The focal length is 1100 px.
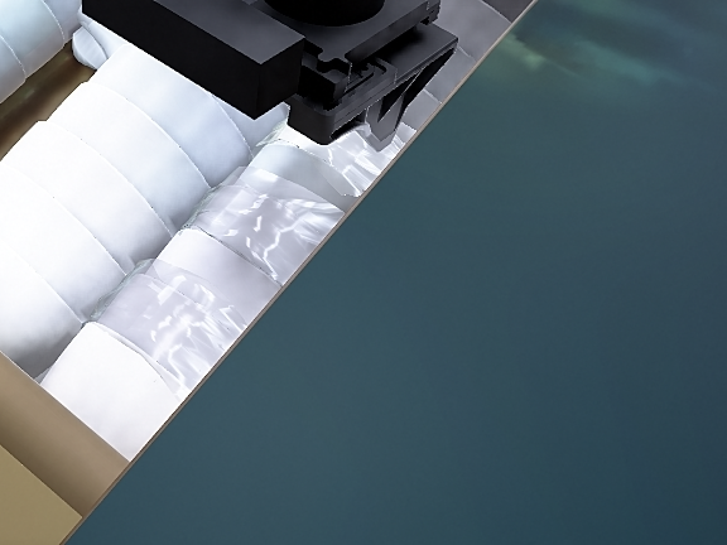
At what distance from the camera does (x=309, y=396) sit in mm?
213

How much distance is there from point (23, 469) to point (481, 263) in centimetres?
18.9

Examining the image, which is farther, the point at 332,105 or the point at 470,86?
the point at 332,105

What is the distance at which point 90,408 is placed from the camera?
1.731 feet

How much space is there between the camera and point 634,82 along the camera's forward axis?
0.25 meters

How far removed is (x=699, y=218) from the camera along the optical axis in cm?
22.9

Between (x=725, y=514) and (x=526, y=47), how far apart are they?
113 mm

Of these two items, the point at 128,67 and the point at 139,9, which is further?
the point at 128,67

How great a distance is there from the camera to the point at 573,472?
20.3 cm

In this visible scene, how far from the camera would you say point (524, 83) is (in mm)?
248

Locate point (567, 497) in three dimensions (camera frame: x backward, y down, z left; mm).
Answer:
(-201, 41, -37)

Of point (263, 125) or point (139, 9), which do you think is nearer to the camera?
point (139, 9)

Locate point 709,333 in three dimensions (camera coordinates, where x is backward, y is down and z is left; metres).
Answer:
(-0.216, 0.012, -0.067)

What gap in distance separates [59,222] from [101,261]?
0.03m

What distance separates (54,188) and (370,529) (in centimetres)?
43.7

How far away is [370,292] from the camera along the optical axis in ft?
0.73

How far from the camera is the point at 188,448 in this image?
208 millimetres

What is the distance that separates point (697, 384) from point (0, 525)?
23.7cm

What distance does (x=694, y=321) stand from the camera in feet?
0.71

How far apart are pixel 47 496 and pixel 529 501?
19.4 centimetres

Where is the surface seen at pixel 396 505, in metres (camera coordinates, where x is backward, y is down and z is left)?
(-0.202, 0.043, -0.006)

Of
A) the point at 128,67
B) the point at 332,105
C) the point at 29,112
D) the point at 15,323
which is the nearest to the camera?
the point at 332,105

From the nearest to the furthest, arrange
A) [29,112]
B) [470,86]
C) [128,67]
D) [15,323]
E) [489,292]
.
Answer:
[489,292], [470,86], [15,323], [128,67], [29,112]
